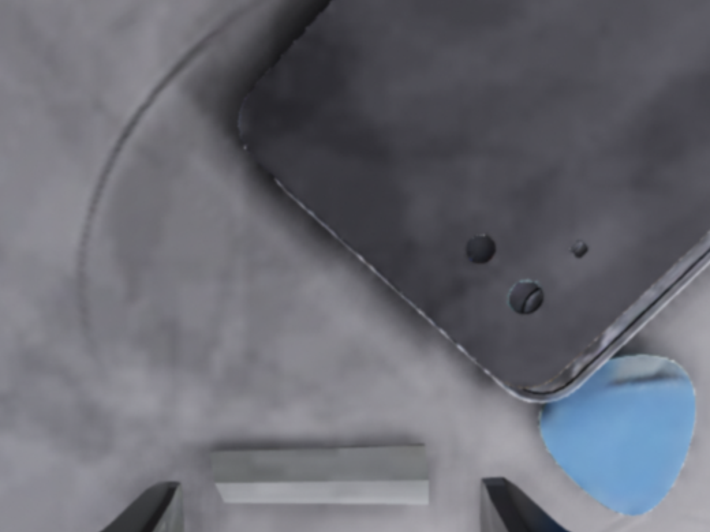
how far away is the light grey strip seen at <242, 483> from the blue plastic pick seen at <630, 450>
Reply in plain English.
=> I get 7.7 cm.
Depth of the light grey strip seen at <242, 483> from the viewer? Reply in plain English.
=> About 19.8 cm.
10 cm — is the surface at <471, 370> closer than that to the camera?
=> Nope.
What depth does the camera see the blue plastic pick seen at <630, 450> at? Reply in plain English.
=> Estimated at 20.2 cm.
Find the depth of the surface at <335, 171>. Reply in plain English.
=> It's about 17.7 cm away.
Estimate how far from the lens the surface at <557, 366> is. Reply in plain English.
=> It's roughly 18.8 cm from the lens.
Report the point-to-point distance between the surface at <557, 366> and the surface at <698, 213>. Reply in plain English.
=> It's about 3.7 cm.
